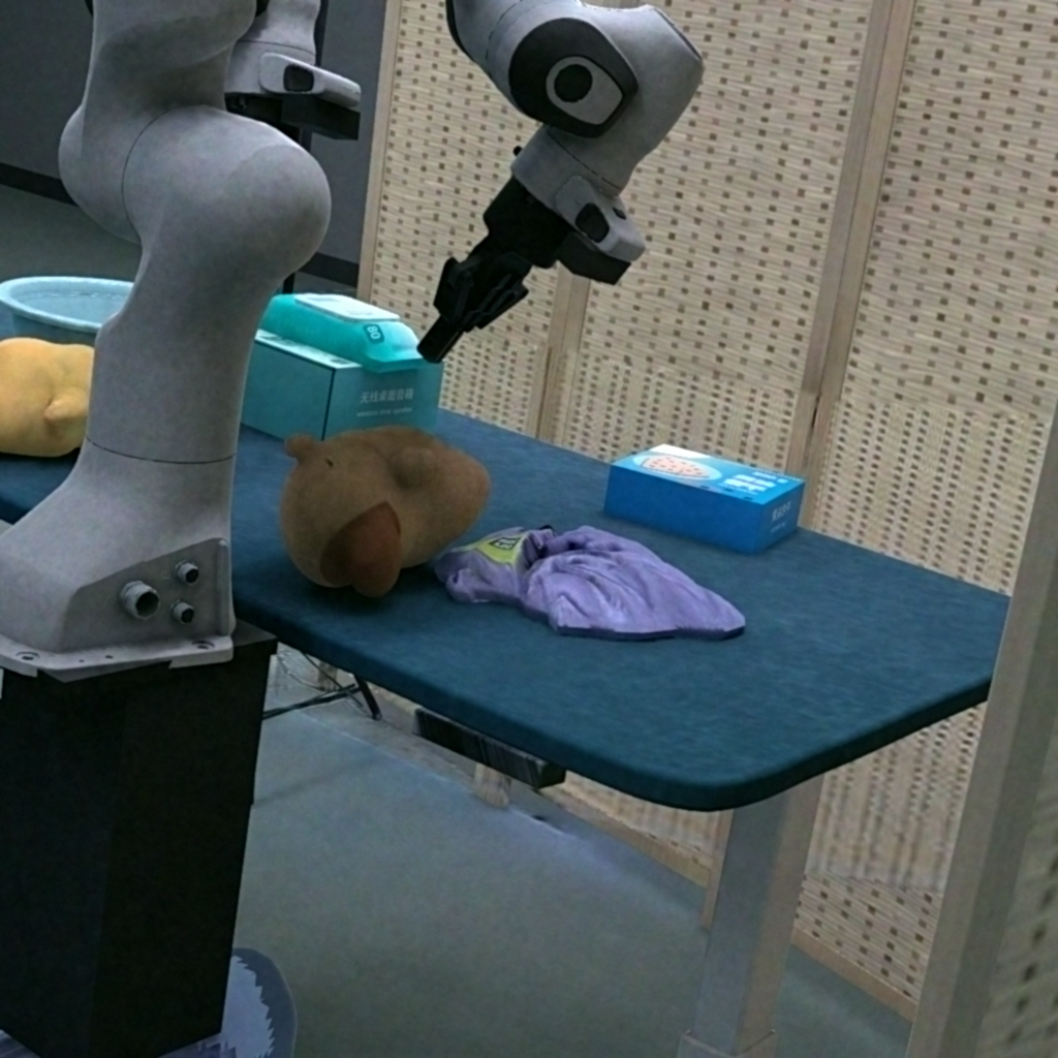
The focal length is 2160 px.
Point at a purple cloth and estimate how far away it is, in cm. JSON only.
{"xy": [626, 586], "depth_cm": 181.8}
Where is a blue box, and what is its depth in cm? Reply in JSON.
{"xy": [661, 479], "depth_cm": 212.7}
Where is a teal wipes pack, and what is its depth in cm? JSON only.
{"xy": [372, 342], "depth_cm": 221.6}
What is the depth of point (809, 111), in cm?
273.7
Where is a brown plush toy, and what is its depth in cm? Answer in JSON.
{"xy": [396, 488], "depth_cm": 179.0}
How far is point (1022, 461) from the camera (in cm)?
251.3
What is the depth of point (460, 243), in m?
3.263
